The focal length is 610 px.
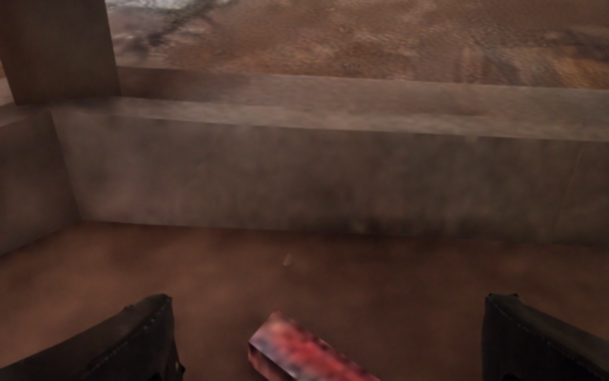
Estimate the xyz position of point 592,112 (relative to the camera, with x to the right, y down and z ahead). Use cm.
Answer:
(8.2, -2.2, 17.5)

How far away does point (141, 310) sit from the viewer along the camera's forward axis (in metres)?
0.09

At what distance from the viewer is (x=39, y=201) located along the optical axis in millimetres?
147

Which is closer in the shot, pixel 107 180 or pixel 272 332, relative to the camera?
pixel 272 332

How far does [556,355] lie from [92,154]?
0.11m

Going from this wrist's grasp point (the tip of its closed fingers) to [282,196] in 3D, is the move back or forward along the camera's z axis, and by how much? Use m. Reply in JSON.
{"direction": "forward", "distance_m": 0.044}

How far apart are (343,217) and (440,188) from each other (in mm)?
25

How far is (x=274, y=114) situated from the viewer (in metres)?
0.14

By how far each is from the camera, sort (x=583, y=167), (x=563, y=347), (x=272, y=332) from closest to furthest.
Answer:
(x=563, y=347) → (x=272, y=332) → (x=583, y=167)

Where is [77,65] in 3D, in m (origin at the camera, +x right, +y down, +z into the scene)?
(-0.051, -0.028, 0.138)

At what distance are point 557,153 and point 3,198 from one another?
12.7 centimetres

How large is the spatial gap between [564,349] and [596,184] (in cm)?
8.1

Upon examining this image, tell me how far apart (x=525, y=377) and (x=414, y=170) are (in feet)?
0.22

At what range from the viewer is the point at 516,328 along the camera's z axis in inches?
3.45

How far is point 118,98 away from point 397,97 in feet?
0.26

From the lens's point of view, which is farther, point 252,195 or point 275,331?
point 252,195

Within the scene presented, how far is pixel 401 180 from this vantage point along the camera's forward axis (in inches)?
5.74

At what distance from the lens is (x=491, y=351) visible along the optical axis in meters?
0.10

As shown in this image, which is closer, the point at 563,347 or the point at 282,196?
the point at 563,347

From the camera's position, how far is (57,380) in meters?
0.06

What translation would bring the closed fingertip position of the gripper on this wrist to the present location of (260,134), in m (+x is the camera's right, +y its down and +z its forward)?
(-0.014, -0.036, 0.034)

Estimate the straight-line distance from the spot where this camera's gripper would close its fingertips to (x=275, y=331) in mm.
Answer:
17

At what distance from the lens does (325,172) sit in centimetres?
14.5

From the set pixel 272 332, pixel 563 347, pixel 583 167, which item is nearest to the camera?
pixel 563 347

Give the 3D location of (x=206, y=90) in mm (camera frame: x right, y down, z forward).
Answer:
(-29, -29, 179)

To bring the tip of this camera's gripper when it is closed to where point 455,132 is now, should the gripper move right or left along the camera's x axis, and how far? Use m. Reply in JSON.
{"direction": "right", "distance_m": 0.030}

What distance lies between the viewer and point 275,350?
0.12 meters
